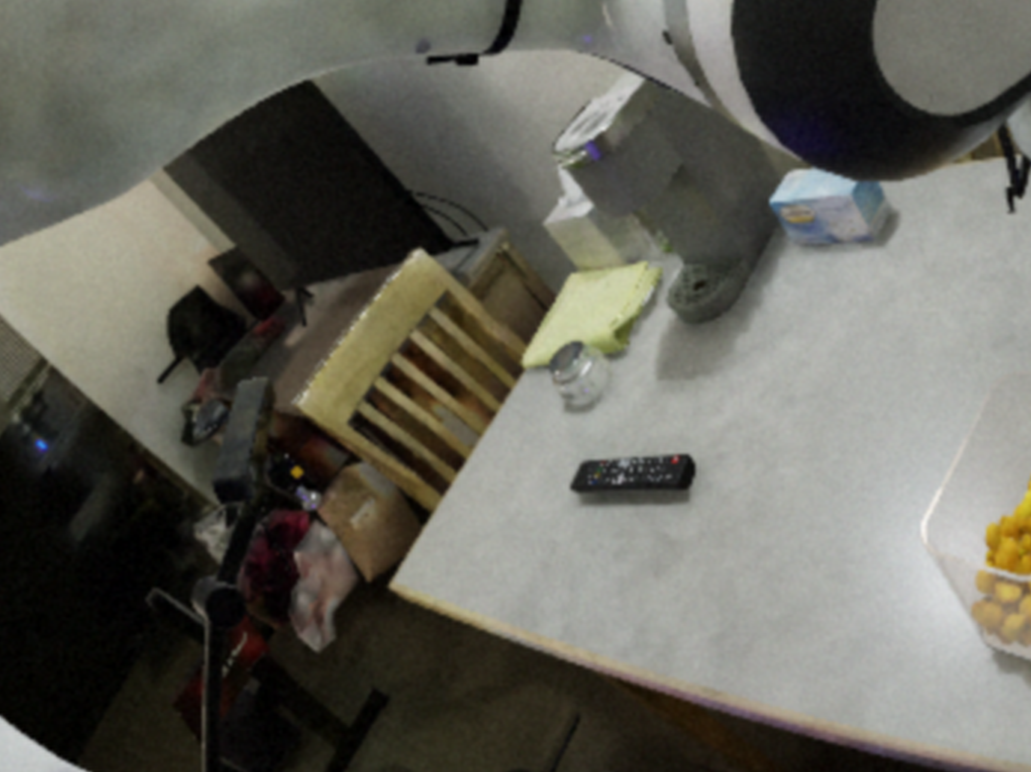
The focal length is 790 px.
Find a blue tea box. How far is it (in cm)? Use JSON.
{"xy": [815, 212], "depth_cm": 98.3}
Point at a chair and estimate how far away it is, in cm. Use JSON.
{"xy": [337, 375], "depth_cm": 145.0}
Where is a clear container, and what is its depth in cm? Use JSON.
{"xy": [1005, 429], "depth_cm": 54.7}
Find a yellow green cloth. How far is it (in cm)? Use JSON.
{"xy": [601, 298], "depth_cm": 121.6}
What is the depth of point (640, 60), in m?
0.260
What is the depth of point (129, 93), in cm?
14.0
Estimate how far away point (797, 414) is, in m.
0.848
